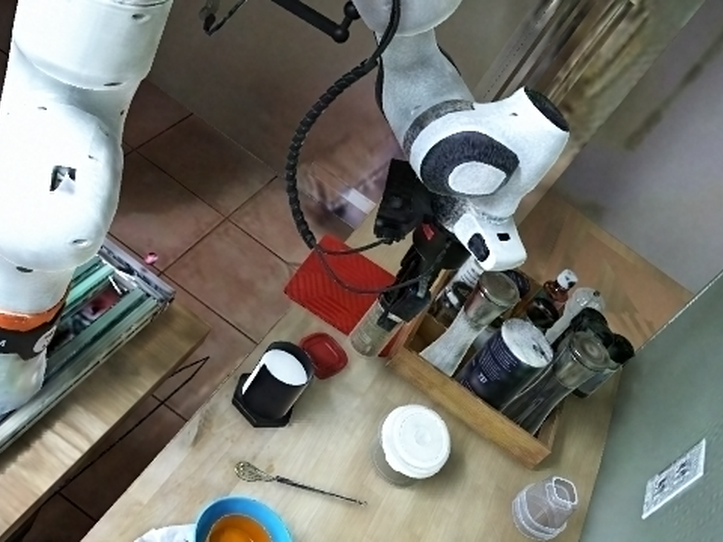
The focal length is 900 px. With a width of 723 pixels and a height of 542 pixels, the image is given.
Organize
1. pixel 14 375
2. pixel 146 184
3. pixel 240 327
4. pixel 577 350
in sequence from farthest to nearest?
pixel 146 184 → pixel 240 327 → pixel 577 350 → pixel 14 375

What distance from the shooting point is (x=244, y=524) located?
1015 mm

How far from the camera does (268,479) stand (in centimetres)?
109.6

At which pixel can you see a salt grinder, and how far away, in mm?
(494,283), 1244 mm

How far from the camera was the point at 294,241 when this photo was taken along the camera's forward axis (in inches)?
113.21

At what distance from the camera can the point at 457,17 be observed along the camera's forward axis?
2580 mm

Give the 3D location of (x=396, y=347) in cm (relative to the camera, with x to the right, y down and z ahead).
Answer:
(5.3, 11.4, 135.9)

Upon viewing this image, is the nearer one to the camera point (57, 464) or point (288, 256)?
point (57, 464)

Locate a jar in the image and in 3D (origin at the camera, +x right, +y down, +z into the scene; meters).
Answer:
(368, 344), at (0.009, 0.096, 1.192)

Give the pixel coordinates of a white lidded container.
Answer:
(414, 441)

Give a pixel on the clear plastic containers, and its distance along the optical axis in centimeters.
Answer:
[552, 515], 120.3 centimeters

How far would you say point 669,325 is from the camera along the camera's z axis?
153.6 cm

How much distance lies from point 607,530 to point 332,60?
6.273ft

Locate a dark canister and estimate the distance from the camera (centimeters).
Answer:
(496,357), 126.7 centimeters

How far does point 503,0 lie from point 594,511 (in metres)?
1.630

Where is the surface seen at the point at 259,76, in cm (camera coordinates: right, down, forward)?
(-32.7, -62.8, 291.5)

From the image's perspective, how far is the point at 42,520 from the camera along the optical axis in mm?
1885

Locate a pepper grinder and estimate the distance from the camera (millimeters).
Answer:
(553, 383), 1274 millimeters

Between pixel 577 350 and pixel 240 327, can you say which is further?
pixel 240 327

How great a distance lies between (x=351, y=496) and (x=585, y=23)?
1745 mm

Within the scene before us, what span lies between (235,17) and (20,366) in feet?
6.839

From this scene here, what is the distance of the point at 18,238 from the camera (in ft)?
2.393

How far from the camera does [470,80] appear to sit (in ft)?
8.721
